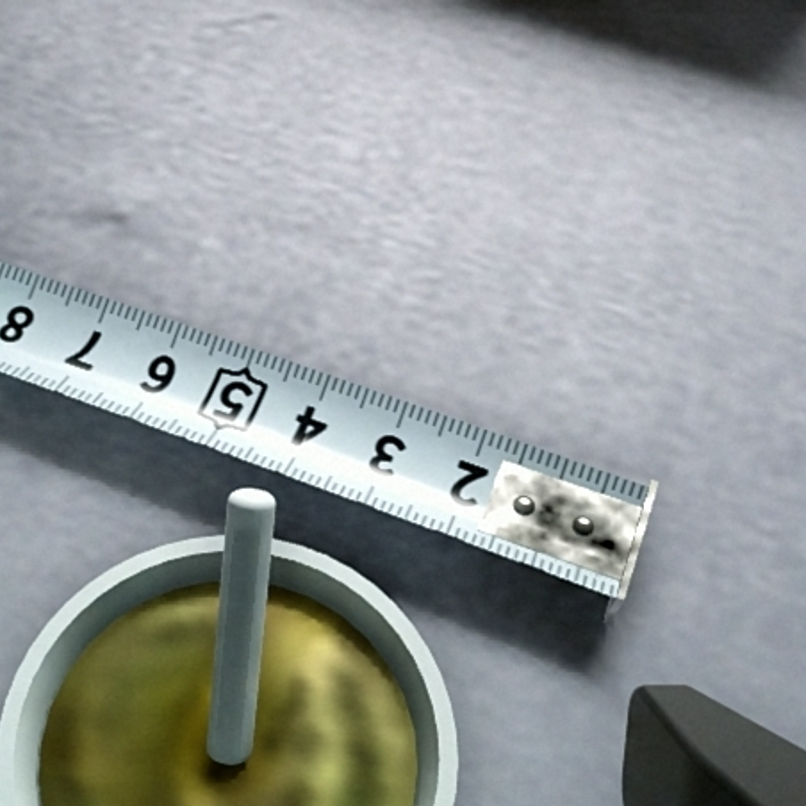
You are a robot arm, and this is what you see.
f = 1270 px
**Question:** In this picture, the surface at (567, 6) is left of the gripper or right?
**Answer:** right

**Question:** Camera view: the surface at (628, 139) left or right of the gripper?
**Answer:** right

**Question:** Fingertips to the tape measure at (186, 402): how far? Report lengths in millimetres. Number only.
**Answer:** 63

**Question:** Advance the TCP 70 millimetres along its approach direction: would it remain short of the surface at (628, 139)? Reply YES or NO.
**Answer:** YES

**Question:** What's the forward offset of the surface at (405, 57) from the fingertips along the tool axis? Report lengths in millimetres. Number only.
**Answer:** 112

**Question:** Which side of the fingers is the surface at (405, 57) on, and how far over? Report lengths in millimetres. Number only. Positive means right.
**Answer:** 22

